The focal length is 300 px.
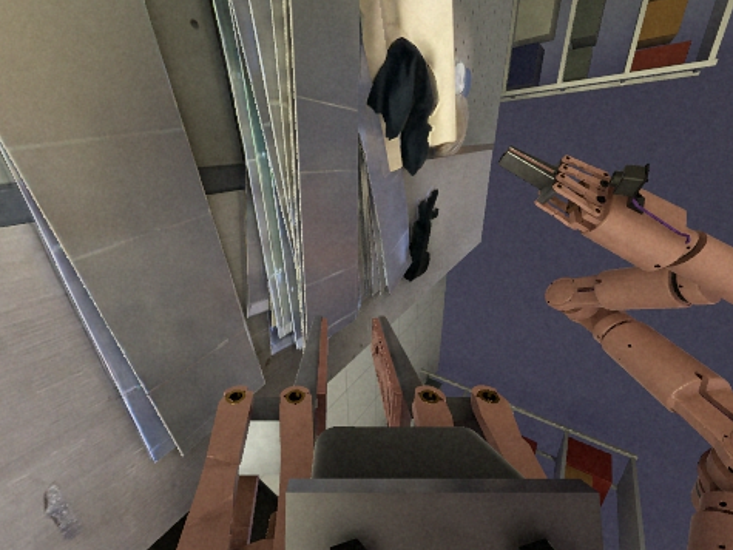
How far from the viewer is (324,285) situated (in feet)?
1.117

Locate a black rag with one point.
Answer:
(397, 88)

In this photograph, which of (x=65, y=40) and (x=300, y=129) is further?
(x=300, y=129)

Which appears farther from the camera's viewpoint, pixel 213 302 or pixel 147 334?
pixel 213 302

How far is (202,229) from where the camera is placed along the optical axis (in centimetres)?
22.8

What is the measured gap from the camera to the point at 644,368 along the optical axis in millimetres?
495

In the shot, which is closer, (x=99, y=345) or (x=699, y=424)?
(x=99, y=345)

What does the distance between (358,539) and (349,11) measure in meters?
0.384

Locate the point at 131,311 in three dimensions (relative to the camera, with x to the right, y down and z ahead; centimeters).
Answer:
(-16.9, 2.6, 19.4)

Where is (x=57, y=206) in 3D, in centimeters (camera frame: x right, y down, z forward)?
(-17.9, -4.0, 15.1)

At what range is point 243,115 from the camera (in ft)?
0.792

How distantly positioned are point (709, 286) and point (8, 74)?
2.054 feet

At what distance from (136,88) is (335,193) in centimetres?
19.1

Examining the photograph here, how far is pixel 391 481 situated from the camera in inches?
1.10

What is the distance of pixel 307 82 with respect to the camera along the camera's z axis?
0.861 ft

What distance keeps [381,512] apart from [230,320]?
275 millimetres

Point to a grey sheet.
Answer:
(321, 6)

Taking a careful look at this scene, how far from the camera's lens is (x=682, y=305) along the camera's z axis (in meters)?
0.476

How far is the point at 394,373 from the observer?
0.376 feet
